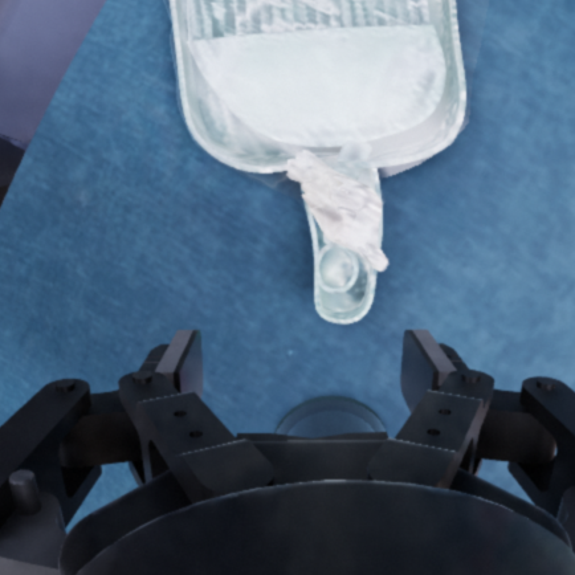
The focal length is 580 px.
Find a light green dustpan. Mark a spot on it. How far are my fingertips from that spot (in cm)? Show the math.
Where the fingertips would meet: at (302, 359), depth ≈ 18.2 cm
Light green dustpan: at (342, 96), depth ≈ 26.4 cm
Forward = object depth - fingertip depth = 26.4 - 18.2 = 8.2 cm
Right of the fingertips ≈ 2.2 cm
Down from the fingertips ≈ -11.3 cm
Straight-line distance = √(forward² + right² + down²) = √(8.2² + 2.2² + (-11.3)²) = 14.1 cm
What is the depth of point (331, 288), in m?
0.278
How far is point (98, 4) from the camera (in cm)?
49.3
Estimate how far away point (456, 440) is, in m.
0.099
